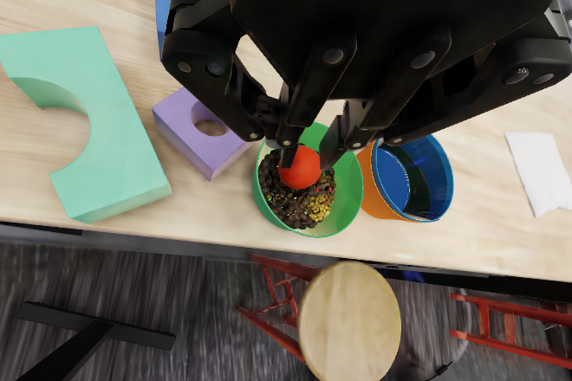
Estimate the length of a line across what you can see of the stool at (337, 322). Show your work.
Physical size ≈ 53.4 cm
Endpoints: (268, 306), (400, 338)
Apparent size = √((400 - 268)² + (338 - 306)²) = 136 px
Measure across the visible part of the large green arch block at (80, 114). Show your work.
Physical size ≈ 15.7 cm
Endpoints: (44, 30), (123, 212)
Apparent size = √((123 - 44)² + (212 - 30)²) = 198 px
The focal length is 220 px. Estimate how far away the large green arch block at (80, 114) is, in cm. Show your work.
Distance from the camera = focal length · physical size / apparent size = 220 · 15.7 / 198 = 17.4 cm
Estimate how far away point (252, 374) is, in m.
1.137
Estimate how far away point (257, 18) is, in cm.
6.0
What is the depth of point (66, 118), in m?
0.205
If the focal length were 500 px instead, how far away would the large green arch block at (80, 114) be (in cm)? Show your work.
Distance from the camera = focal length · physical size / apparent size = 500 · 15.7 / 198 = 39.6 cm
